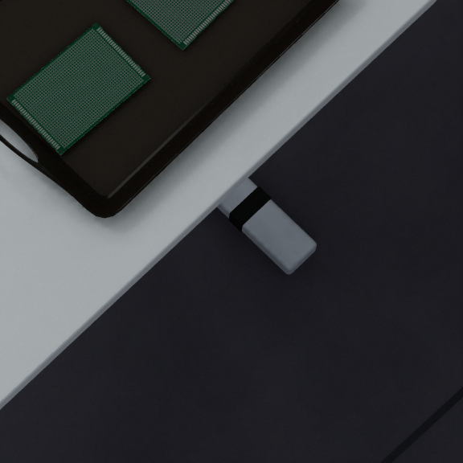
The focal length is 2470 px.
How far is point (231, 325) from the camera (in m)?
3.271
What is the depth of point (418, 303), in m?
3.274
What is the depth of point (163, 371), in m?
3.254
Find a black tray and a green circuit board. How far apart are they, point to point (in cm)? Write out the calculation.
Black tray: pixel (107, 174), depth ≈ 242.6 cm
Green circuit board: pixel (69, 103), depth ≈ 244.4 cm
Offset in the image plane ≈ 8.0 cm
Depth offset = 244.4 - 242.6 = 1.8 cm
Total distance = √(offset in the image plane² + depth offset²) = √(8.0² + 1.8²) = 8.2 cm
